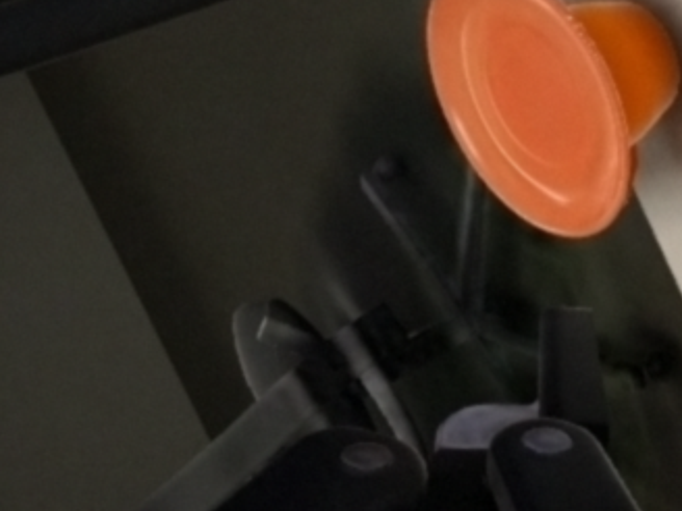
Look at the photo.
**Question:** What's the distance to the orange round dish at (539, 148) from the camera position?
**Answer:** About 40.4 centimetres.

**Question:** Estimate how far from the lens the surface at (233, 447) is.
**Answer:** About 168.2 centimetres.

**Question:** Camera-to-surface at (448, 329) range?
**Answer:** About 204.2 centimetres.

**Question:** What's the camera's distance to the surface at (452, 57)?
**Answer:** About 42.0 centimetres.

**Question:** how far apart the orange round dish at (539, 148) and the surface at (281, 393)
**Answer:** About 134.2 centimetres.

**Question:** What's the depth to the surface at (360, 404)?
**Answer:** About 180.2 centimetres.

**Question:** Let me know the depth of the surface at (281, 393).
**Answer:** About 171.9 centimetres.

